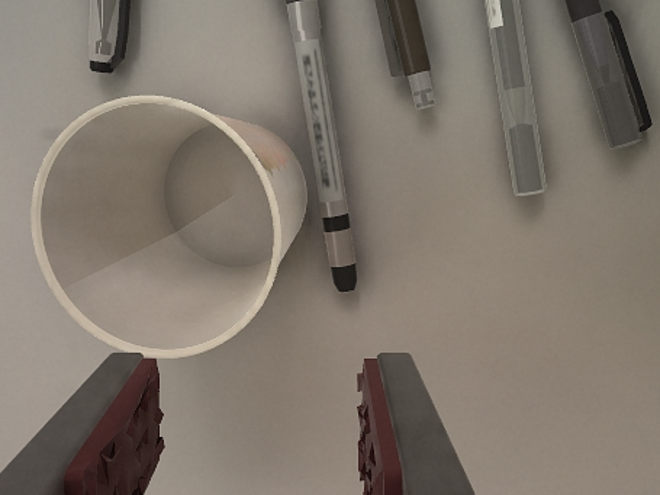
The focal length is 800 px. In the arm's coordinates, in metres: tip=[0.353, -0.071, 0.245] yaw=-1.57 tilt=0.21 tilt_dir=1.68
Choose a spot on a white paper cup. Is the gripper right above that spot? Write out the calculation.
White paper cup: at (131, 199)
Where the gripper would land: (385, 234)
Offset right in the image ≈ -0.080 m
Offset up in the image ≈ 0.013 m
Image right, in the arm's axes = (cos(yaw), sin(yaw)) = (cos(-1.57), sin(-1.57)) = (0.001, -1.000)
Image up, in the arm's axes = (-sin(yaw), cos(yaw)) = (1.000, 0.001)
Move = offset right × image right + offset up × image up = -0.080 × (0.001, -1.000) + 0.013 × (1.000, 0.001) = (0.013, 0.080) m
Target = tip + move = (0.353, -0.071) + (0.013, 0.080) = (0.366, 0.009) m
Distance to move = √(0.013² + 0.080²) = 0.081 m
Lined up (within 0.02 m)? 0.081 ≥ 0.02, so no
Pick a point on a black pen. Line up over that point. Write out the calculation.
Black pen: at (598, 47)
Where the gripper would land: (385, 234)
Offset right in the image ≈ 0.064 m
Offset up in the image ≈ 0.060 m
Image right, in the arm's axes = (cos(yaw), sin(yaw)) = (cos(-1.57), sin(-1.57)) = (0.001, -1.000)
Image up, in the arm's axes = (-sin(yaw), cos(yaw)) = (1.000, 0.001)
Move = offset right × image right + offset up × image up = 0.064 × (0.001, -1.000) + 0.060 × (1.000, 0.001) = (0.060, -0.064) m
Target = tip + move = (0.353, -0.071) + (0.060, -0.064) = (0.413, -0.135) m
Distance to move = √(0.060² + (-0.064)²) = 0.088 m
Lined up before the move (within 0.02 m)? 0.088 ≥ 0.02, so no
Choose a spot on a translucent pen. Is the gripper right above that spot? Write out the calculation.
Translucent pen: at (517, 83)
Where the gripper would land: (385, 234)
Offset right in the image ≈ 0.041 m
Offset up in the image ≈ 0.049 m
Image right, in the arm's axes = (cos(yaw), sin(yaw)) = (cos(-1.57), sin(-1.57)) = (0.001, -1.000)
Image up, in the arm's axes = (-sin(yaw), cos(yaw)) = (1.000, 0.001)
Move = offset right × image right + offset up × image up = 0.041 × (0.001, -1.000) + 0.049 × (1.000, 0.001) = (0.049, -0.041) m
Target = tip + move = (0.353, -0.071) + (0.049, -0.041) = (0.402, -0.112) m
Distance to move = √(0.049² + (-0.041)²) = 0.064 m
Lined up (within 0.02 m)? 0.064 ≥ 0.02, so no
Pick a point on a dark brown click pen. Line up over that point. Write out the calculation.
Dark brown click pen: at (417, 61)
Where the gripper would land: (385, 234)
Offset right in the image ≈ 0.010 m
Offset up in the image ≈ 0.056 m
Image right, in the arm's axes = (cos(yaw), sin(yaw)) = (cos(-1.57), sin(-1.57)) = (0.001, -1.000)
Image up, in the arm's axes = (-sin(yaw), cos(yaw)) = (1.000, 0.001)
Move = offset right × image right + offset up × image up = 0.010 × (0.001, -1.000) + 0.056 × (1.000, 0.001) = (0.056, -0.010) m
Target = tip + move = (0.353, -0.071) + (0.056, -0.010) = (0.409, -0.081) m
Distance to move = √(0.056² + (-0.010)²) = 0.057 m
Lined up before the move (within 0.02 m)? 0.057 ≥ 0.02, so no
